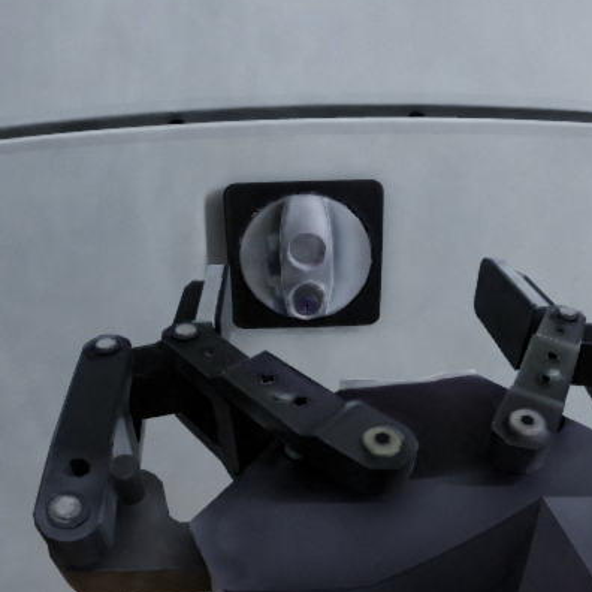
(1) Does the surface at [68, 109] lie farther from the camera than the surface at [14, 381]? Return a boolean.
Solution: False
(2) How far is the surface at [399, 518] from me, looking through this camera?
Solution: 7 cm
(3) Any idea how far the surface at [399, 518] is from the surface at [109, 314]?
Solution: 25 cm
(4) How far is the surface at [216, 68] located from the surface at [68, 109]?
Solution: 10 cm
